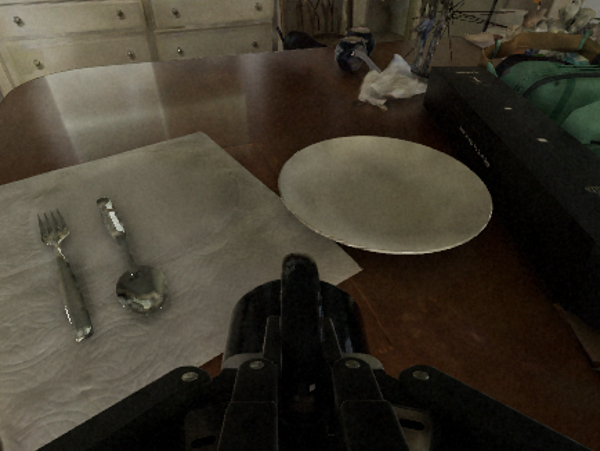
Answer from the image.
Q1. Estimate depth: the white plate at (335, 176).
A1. Around 44.0cm

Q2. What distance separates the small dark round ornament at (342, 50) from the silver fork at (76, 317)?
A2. Around 70.3cm

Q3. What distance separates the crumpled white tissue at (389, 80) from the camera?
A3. Around 67.1cm

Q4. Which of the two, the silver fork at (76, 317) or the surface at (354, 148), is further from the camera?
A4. The surface at (354, 148)

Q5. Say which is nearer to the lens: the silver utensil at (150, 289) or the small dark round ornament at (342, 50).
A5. The silver utensil

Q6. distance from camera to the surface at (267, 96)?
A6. Around 66.8cm

